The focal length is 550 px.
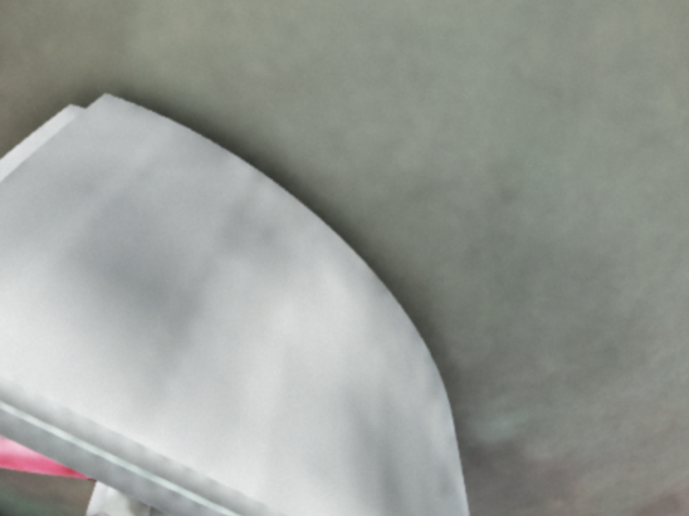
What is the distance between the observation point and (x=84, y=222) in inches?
1.98

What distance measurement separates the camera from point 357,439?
0.186 feet

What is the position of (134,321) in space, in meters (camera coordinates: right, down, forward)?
(-0.018, 0.005, 0.045)

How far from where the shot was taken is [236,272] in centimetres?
6.0

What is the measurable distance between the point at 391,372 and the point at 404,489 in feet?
0.063

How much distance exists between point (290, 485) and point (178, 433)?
11 millimetres

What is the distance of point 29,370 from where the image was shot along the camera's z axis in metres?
0.035

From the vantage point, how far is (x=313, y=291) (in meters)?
0.070

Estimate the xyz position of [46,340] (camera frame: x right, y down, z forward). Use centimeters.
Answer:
(-2.3, 0.6, 3.8)

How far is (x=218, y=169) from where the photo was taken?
0.074 m

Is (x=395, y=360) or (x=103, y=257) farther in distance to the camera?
(x=395, y=360)

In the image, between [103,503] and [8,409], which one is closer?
[8,409]

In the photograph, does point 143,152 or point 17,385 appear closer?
point 17,385

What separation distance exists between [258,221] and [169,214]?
0.014 meters

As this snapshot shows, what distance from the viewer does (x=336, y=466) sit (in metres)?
0.051

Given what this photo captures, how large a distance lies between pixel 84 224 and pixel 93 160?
0.042 feet

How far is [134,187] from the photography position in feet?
0.196
